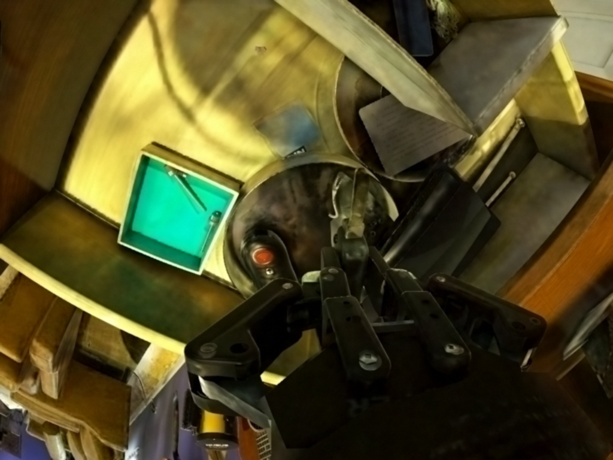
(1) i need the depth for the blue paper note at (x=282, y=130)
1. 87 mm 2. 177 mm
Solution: 2.
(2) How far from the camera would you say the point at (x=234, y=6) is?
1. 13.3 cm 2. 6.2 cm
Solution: 1.
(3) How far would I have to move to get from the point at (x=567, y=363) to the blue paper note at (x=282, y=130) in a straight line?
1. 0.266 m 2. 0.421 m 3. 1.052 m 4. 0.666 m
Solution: 2.
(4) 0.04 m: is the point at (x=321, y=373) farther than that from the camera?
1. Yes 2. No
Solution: 1.
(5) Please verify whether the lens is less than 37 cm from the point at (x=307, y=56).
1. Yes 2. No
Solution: 1.
